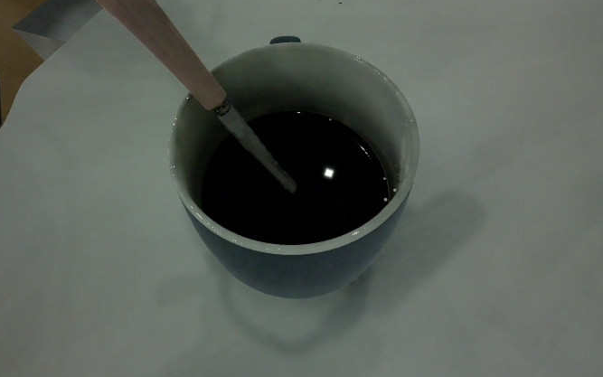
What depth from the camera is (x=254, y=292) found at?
14.6cm

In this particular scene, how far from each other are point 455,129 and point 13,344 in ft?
0.942

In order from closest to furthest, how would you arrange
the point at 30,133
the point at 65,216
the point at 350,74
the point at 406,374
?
the point at 350,74 → the point at 406,374 → the point at 65,216 → the point at 30,133

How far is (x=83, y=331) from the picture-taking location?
0.450ft

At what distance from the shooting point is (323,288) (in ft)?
0.327

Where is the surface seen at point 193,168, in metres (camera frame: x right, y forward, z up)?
(-0.044, 0.107, 0.008)

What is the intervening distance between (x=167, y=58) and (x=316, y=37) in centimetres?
19.1

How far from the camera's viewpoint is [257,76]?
4.34 inches

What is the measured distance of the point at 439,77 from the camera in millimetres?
211

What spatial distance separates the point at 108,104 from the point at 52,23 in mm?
905

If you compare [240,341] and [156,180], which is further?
[156,180]

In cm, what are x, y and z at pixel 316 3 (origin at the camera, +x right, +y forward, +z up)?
(1.4, 25.3, 17.8)

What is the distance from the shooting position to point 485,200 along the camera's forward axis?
0.168 m

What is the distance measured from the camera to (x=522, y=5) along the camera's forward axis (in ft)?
0.808

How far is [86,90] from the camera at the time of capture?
208 millimetres

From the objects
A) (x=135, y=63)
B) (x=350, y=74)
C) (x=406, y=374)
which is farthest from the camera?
(x=135, y=63)

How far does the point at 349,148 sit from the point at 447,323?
99mm

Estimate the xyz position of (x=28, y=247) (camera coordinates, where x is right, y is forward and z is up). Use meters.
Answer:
(-0.165, 0.155, -0.036)

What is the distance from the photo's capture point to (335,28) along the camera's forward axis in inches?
9.31

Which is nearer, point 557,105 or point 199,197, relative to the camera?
point 199,197

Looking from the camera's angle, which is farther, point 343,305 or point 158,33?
point 343,305

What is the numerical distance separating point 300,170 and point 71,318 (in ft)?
0.477

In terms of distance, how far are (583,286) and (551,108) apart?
0.120 m
